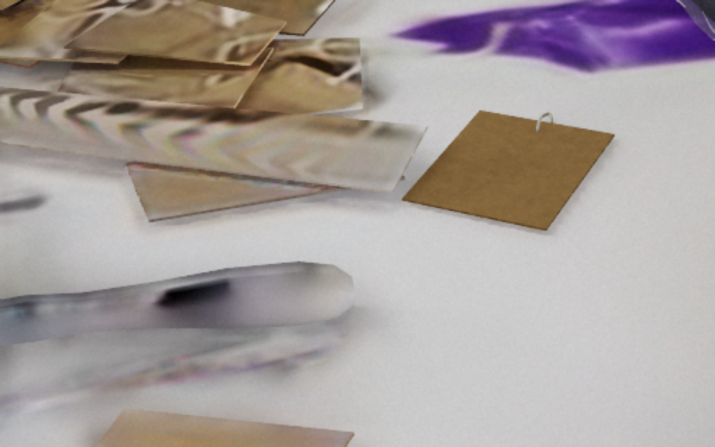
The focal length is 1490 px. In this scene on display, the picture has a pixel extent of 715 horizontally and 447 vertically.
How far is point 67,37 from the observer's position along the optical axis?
476 mm

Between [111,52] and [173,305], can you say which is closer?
[173,305]

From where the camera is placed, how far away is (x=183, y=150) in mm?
411

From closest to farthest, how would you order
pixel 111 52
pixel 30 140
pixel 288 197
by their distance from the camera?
pixel 288 197
pixel 30 140
pixel 111 52

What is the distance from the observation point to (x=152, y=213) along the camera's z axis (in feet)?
1.282

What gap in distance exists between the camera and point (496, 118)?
41.9cm

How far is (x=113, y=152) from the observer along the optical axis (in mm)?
414

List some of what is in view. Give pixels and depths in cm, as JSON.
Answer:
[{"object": "brown paper tag", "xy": [516, 157], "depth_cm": 40.1}]

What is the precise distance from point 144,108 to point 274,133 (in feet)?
0.140

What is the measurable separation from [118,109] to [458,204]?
0.359 ft

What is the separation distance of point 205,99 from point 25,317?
4.77 inches

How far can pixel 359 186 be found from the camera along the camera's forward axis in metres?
0.389

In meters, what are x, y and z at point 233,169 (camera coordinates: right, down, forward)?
(-0.033, -0.014, 0.402)

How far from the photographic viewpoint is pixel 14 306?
0.333 metres

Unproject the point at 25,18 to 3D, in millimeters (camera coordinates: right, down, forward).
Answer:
(-111, -68, 498)

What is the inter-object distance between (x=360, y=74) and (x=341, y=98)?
0.60 inches

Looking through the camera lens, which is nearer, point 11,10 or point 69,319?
point 69,319

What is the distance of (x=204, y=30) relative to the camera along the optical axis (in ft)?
1.534
